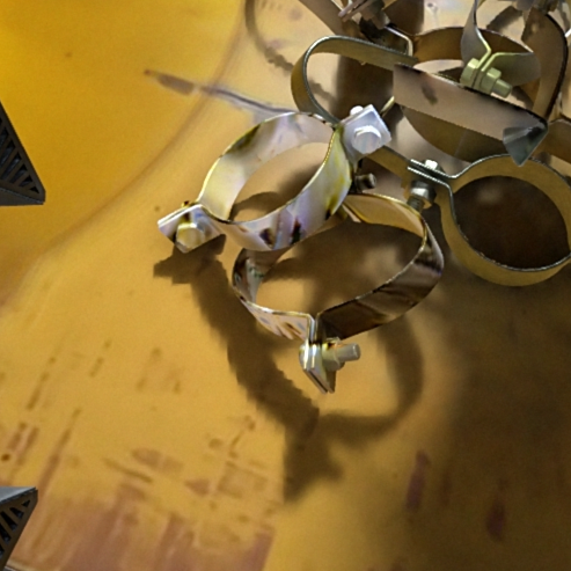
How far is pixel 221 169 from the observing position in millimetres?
354

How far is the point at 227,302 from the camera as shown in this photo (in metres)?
0.350

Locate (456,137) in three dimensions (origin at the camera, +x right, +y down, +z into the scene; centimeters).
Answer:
(6.9, -6.0, 35.0)

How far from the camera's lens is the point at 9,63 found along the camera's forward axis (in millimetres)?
403

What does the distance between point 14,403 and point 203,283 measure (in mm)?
84

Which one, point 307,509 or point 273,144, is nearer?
point 307,509

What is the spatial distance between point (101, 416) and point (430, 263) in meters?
0.134

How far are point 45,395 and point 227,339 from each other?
70 mm

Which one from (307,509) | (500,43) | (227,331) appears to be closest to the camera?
(307,509)

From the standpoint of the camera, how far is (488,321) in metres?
0.345

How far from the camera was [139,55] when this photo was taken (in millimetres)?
405

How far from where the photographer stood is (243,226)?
0.322 meters

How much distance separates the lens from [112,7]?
41.8cm

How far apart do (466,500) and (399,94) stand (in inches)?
5.77

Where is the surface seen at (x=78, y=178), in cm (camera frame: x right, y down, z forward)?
(-8.8, -4.6, 37.6)

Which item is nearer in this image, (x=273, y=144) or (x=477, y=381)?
(x=477, y=381)

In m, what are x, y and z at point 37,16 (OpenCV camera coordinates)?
(-0.117, -0.128, 0.415)

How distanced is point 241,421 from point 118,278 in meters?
0.078

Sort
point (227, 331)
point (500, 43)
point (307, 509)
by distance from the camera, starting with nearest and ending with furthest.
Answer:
point (307, 509)
point (227, 331)
point (500, 43)

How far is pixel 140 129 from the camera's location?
15.23 inches

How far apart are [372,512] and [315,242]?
0.110 meters

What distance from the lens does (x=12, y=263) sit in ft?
1.177

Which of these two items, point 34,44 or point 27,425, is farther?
point 34,44
